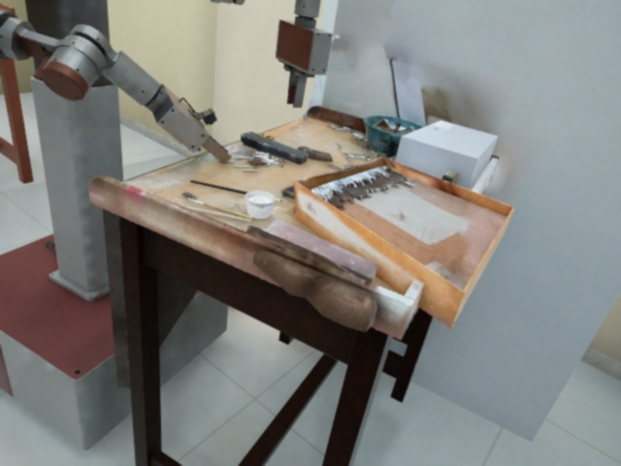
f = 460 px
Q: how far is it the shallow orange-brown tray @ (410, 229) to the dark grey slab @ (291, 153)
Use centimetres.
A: 37.7
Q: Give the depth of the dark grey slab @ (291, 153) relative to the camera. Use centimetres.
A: 99.7
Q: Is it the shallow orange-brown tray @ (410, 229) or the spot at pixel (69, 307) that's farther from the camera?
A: spot at pixel (69, 307)
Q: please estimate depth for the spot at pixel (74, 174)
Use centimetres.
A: 110.6
